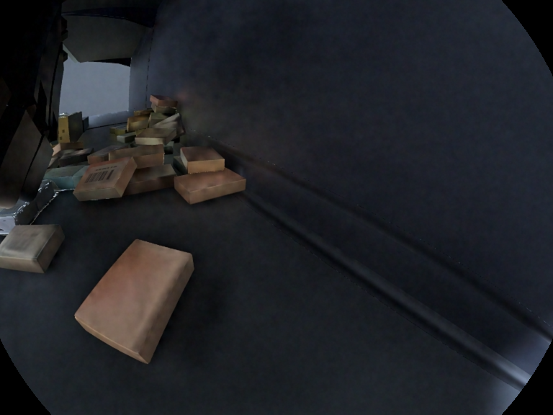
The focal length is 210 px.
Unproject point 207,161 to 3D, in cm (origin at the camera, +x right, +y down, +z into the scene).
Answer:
(-4.6, -3.0, 13.3)

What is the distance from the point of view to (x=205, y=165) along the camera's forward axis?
133 mm

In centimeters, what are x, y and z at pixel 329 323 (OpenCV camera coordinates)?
(1.8, 3.9, 6.2)

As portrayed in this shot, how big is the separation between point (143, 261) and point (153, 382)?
0.131 ft

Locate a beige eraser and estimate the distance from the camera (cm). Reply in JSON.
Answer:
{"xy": [41, 243], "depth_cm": 4.9}

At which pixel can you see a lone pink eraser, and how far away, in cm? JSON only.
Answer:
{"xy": [160, 272], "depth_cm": 5.9}

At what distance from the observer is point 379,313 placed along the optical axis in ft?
0.218

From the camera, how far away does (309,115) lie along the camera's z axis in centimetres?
9.4

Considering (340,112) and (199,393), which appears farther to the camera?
(340,112)

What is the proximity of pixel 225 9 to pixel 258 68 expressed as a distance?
0.283 feet

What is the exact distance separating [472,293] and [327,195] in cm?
8.0

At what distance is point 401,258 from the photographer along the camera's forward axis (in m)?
0.076

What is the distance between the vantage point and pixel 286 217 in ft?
0.388

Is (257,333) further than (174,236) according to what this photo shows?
No

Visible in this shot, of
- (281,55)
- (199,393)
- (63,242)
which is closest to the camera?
(199,393)

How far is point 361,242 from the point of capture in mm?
90

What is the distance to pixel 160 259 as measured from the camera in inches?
2.51

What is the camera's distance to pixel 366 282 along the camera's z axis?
0.264 ft

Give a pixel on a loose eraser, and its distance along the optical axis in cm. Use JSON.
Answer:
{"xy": [212, 181], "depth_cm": 12.5}

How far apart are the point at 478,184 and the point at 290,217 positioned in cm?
9.4
